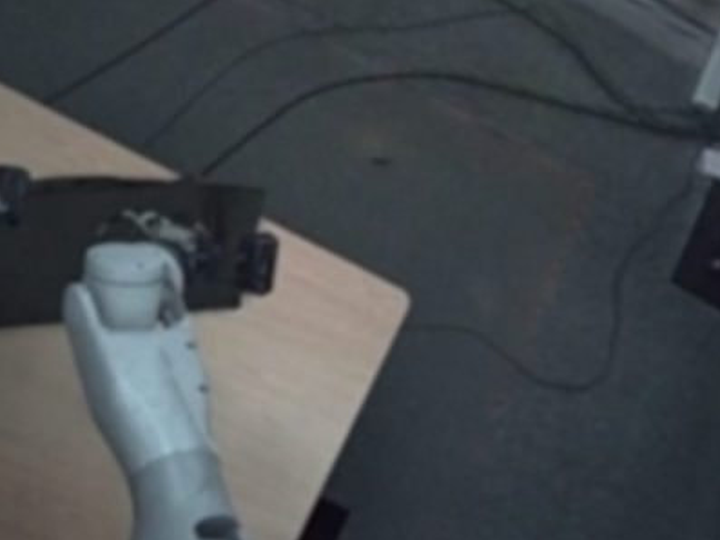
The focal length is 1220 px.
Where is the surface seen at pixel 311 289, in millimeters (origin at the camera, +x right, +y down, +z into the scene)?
(-70, 28, 1892)

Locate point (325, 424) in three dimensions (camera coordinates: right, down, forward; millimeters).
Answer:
(-46, 226, 1835)

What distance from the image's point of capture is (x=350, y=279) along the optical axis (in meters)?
1.908

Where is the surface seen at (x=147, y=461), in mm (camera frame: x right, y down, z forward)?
(-189, 174, 1176)

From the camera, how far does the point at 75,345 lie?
1257 millimetres

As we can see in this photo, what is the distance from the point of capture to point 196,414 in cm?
121.2

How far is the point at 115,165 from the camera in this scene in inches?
74.39

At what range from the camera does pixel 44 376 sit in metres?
1.783

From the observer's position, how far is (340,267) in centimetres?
191.1

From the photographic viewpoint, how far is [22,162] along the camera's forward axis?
6.118 ft

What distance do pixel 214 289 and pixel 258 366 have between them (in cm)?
13.2

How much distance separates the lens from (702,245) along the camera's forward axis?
2738mm

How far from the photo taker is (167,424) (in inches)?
46.81
